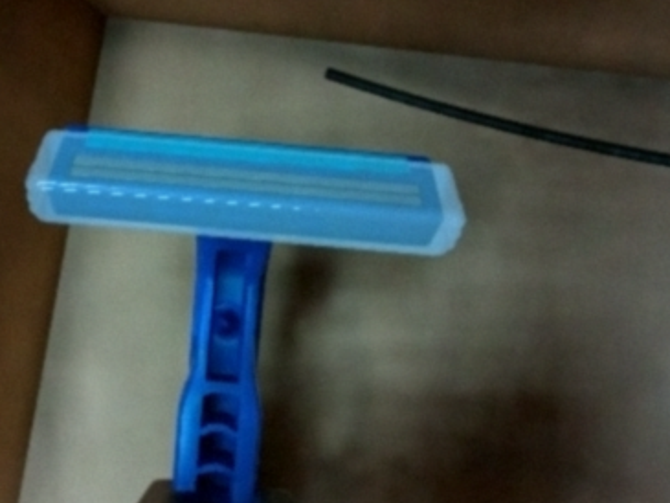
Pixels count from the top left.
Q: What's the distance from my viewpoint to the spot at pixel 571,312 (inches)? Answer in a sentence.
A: The spot at pixel 571,312 is at a depth of 4.6 inches.
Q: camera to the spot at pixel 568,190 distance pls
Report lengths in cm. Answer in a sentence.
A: Looking through the camera, the spot at pixel 568,190 is about 11.8 centimeters away.
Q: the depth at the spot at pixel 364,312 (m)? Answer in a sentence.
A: The z-distance from the camera to the spot at pixel 364,312 is 0.121 meters.
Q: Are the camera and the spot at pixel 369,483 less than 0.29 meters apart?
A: yes
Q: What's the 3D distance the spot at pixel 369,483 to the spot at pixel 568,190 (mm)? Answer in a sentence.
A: Measured point to point, the spot at pixel 369,483 and the spot at pixel 568,190 are 52 millimeters apart.
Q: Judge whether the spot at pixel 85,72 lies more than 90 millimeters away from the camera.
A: yes
